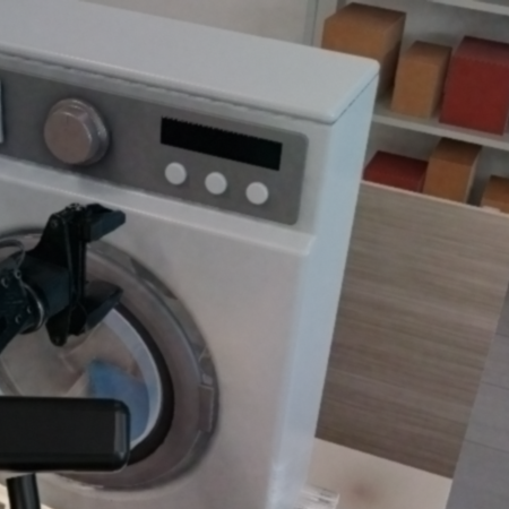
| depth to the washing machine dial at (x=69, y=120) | 65 centimetres. |
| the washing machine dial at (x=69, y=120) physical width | 5 centimetres. |
